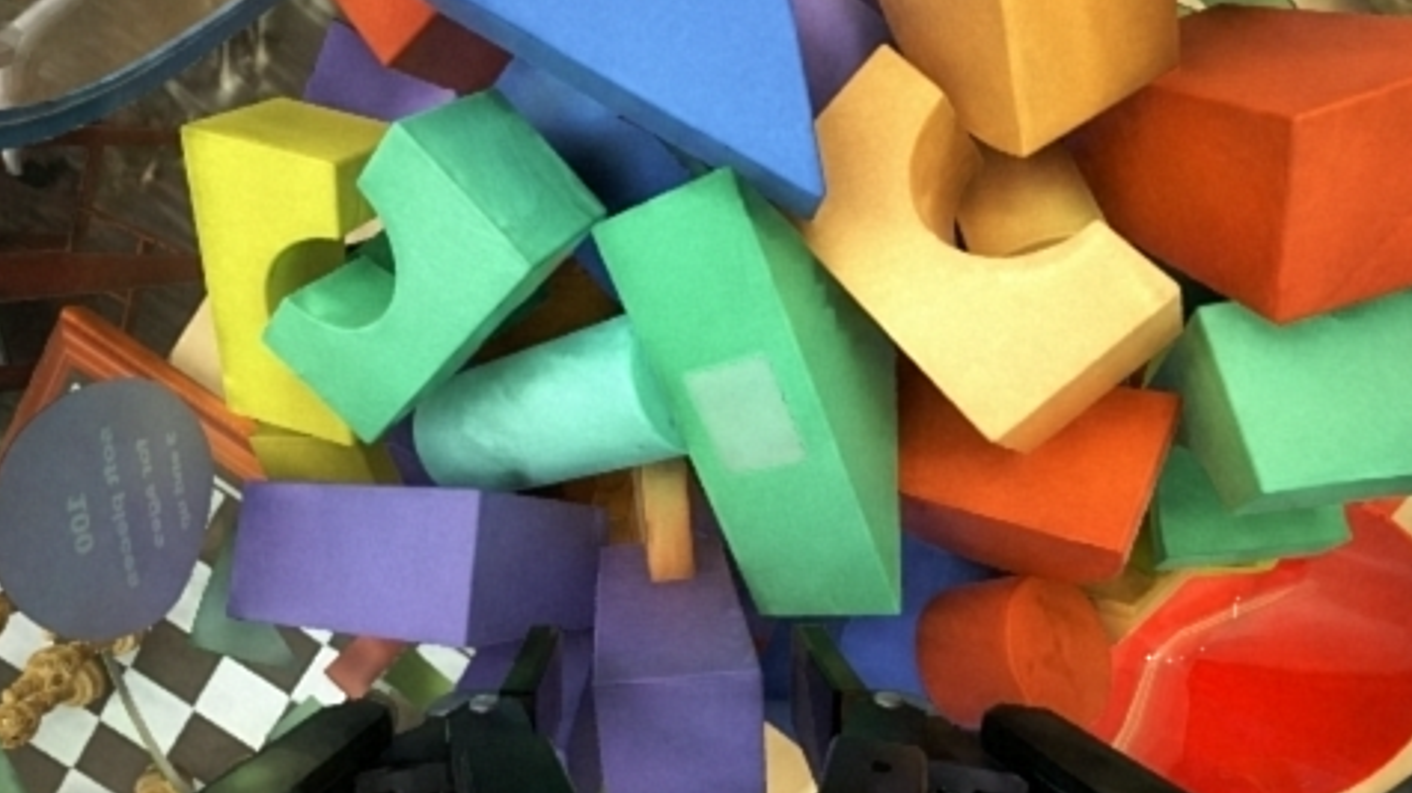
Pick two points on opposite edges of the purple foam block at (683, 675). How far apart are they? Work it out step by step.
True size ≈ 3.6 cm
Edge pixels: (594, 679), (760, 672)
Size in the image = √((760 - 594)² + (679 - 672)²) = 166 px
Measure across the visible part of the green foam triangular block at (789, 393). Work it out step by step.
True size ≈ 10.1 cm
Edge pixels: (695, 180), (886, 614)
Size in the image = √((886 - 695)² + (614 - 180)²) = 474 px
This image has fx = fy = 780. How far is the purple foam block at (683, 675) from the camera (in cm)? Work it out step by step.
Depth = focal length · true size / size in the image = 780 · 3.6 / 166 = 16.9 cm
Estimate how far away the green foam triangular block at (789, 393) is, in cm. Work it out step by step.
Depth = focal length · true size / size in the image = 780 · 10.1 / 474 = 16.6 cm
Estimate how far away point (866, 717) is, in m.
0.121
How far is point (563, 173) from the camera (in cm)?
16.8
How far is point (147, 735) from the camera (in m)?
0.168
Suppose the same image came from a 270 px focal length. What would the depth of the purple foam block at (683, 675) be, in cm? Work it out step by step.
Depth = focal length · true size / size in the image = 270 · 3.6 / 166 = 5.9 cm
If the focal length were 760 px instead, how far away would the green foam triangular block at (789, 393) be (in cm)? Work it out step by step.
Depth = focal length · true size / size in the image = 760 · 10.1 / 474 = 16.2 cm
